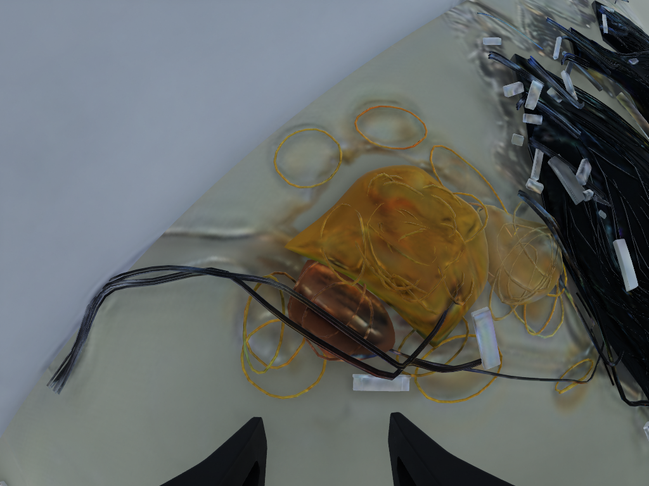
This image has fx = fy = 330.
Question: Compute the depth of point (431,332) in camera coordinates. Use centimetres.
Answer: 15.1 cm

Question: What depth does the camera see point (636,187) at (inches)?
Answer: 6.0 in

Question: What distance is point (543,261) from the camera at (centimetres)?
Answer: 16.2 cm

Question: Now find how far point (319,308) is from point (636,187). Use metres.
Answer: 0.223 m

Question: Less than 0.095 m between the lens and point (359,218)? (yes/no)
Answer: no

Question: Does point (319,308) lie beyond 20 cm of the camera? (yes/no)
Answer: no

